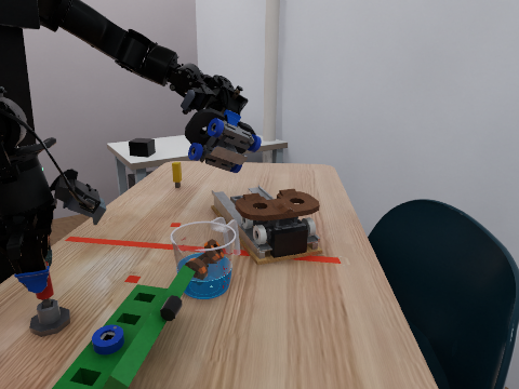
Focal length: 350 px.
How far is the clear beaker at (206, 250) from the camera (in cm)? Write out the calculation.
Real size ≈ 11.3 cm
Edges: (201, 221), (216, 296)
Apparent size = √((216 − 201)² + (296 − 221)²) = 76 px
Depth = focal length × real size ÷ apparent size = 350 × 11.3 ÷ 76 = 52.0 cm
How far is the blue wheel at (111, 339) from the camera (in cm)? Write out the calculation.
Real size ≈ 3.2 cm
Edges: (92, 339), (124, 339)
Apparent size = 124 − 92 = 32 px
Depth = focal length × real size ÷ apparent size = 350 × 3.2 ÷ 32 = 35.0 cm
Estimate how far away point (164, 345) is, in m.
0.40
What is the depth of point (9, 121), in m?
0.34
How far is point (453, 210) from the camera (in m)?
0.57
